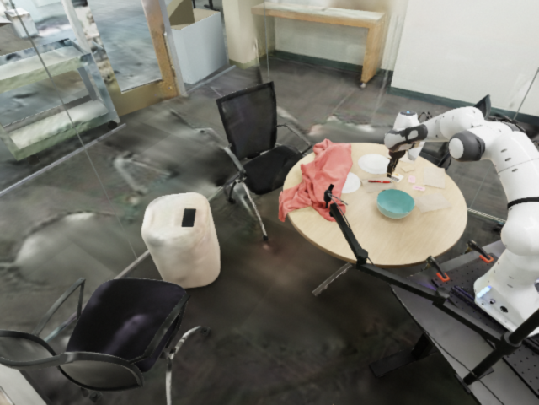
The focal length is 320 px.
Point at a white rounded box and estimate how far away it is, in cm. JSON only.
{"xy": [193, 240], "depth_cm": 181.9}
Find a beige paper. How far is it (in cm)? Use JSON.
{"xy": [369, 186], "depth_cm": 170.8}
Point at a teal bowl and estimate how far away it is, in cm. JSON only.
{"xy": [386, 204], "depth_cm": 160.6}
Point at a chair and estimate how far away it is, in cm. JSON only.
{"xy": [118, 342], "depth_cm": 142.2}
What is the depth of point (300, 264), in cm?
224.0
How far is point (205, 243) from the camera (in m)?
1.898
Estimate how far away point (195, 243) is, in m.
1.844
